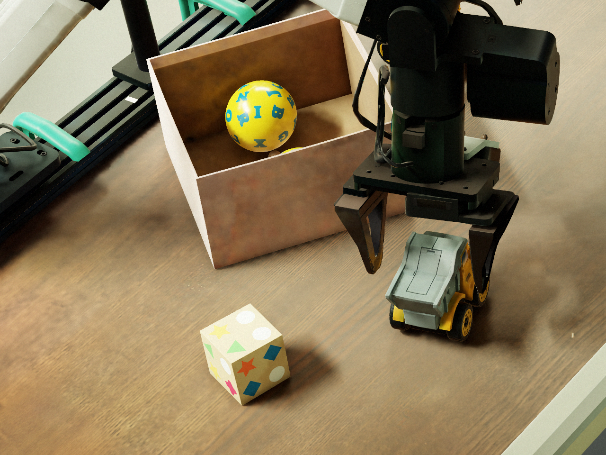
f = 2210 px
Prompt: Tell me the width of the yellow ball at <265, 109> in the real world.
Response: approximately 0.06 m

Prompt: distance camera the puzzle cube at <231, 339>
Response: approximately 1.77 m

